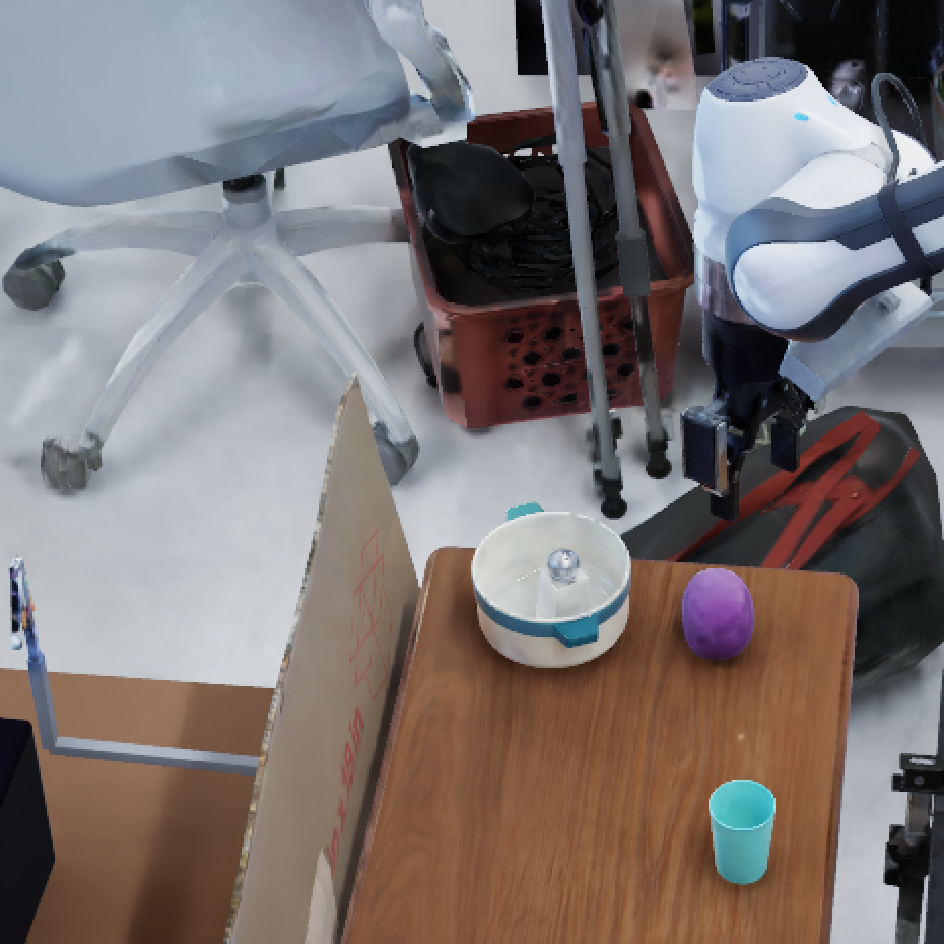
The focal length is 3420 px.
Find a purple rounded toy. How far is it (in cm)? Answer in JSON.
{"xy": [707, 618], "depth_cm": 265.4}
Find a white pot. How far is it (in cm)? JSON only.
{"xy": [518, 569], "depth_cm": 275.2}
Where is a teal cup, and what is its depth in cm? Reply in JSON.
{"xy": [750, 845], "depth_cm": 247.5}
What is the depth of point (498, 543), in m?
2.721
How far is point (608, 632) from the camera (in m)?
2.672
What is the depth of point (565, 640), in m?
2.627
